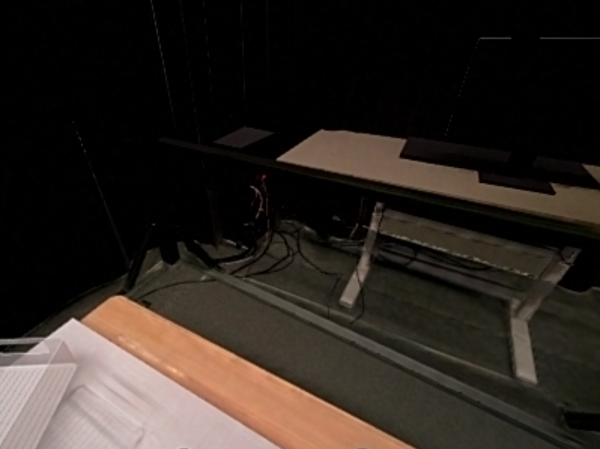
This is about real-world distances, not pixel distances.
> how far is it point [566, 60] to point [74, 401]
about 59.8 inches
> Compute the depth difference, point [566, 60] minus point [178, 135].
about -16.8 inches
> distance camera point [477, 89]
about 44.2 inches
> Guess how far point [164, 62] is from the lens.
about 49.1 inches
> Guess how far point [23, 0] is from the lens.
about 34.1 inches
